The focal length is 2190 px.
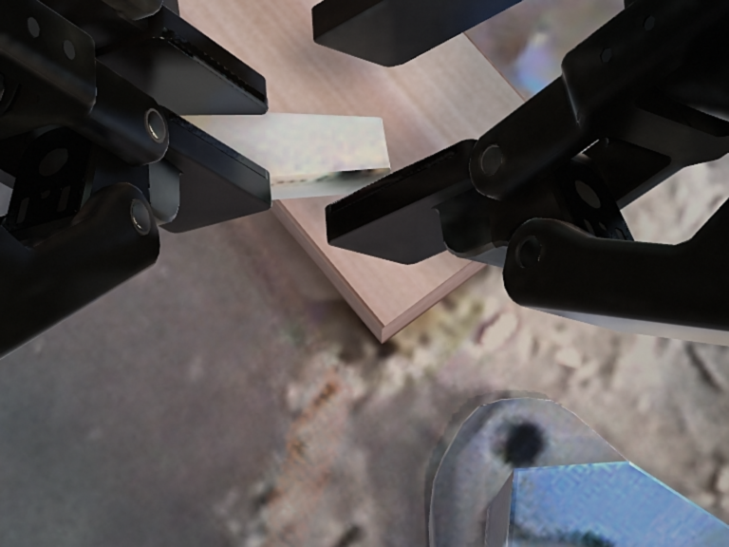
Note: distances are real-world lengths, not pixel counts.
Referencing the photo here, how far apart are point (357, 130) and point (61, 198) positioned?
0.075 metres

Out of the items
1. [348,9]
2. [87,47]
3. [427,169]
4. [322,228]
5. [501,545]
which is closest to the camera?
[87,47]

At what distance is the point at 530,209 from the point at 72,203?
0.074 metres

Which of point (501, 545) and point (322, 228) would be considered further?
point (322, 228)

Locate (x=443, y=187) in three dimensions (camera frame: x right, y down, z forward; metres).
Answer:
(0.013, -0.014, 0.366)

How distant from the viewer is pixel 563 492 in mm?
501

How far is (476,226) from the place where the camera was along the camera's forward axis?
1.191ft

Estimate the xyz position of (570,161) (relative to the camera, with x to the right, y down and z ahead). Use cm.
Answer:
(3.4, -1.8, 35.9)

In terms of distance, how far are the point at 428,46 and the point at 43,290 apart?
0.390ft

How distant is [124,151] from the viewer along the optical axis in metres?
0.348

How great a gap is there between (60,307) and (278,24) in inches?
12.15

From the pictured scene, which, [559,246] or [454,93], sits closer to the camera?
[559,246]

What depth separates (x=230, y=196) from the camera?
384mm

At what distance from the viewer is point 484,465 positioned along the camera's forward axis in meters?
0.559

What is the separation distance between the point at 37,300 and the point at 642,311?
89mm

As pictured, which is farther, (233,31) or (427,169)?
(233,31)

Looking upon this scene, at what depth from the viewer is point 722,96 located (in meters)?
0.326

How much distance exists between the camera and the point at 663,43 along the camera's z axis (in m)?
0.327

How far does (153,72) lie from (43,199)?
44mm

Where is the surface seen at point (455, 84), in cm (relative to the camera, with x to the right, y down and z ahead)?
(2.5, -5.3, 60.9)

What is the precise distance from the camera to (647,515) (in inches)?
19.65

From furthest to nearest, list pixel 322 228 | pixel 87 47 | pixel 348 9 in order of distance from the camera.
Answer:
pixel 322 228 → pixel 348 9 → pixel 87 47

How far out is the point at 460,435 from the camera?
1.844 feet
